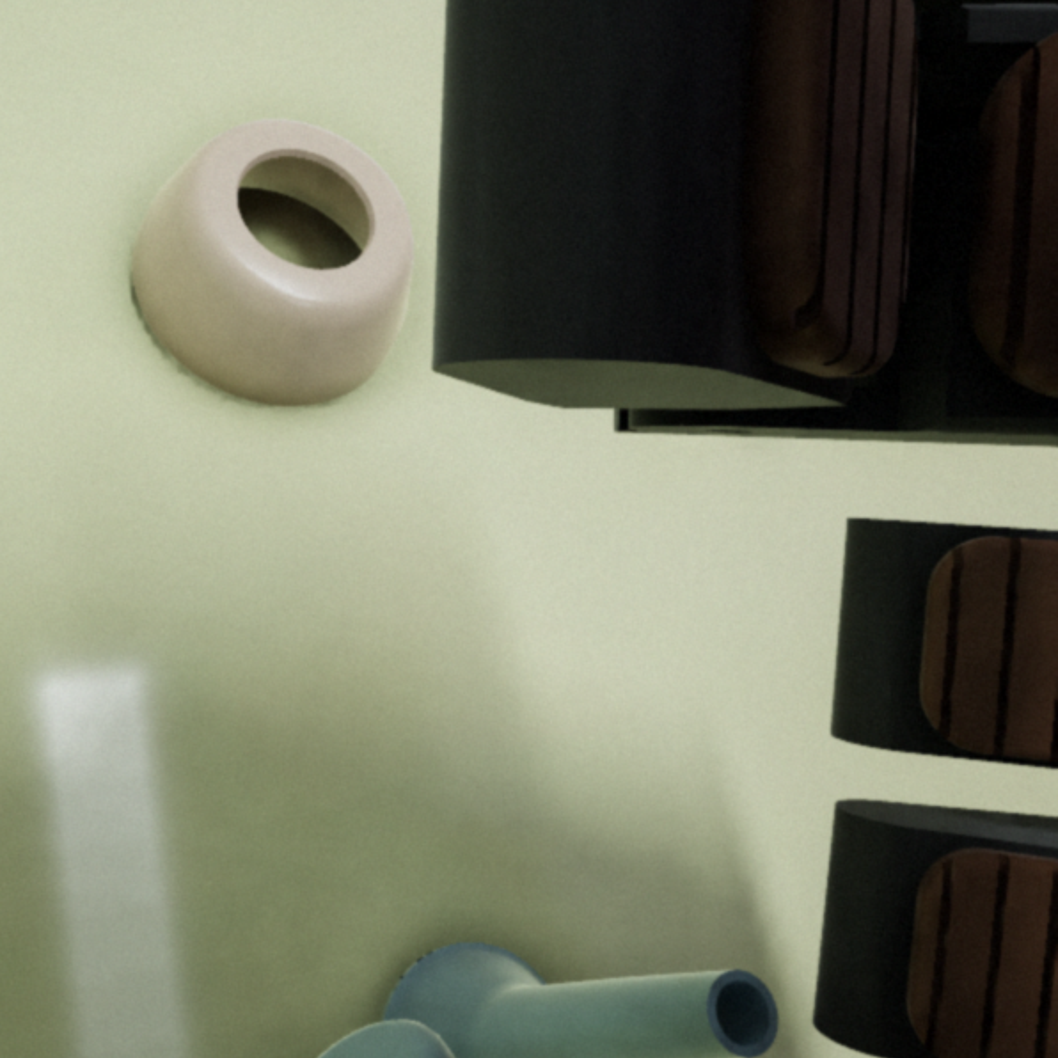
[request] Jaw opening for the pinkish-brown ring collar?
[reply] A gripper closing on the pinkish-brown ring collar needs an opening of about 3.6 cm.
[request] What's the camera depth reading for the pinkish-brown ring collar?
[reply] The depth of the pinkish-brown ring collar is 16.0 cm.
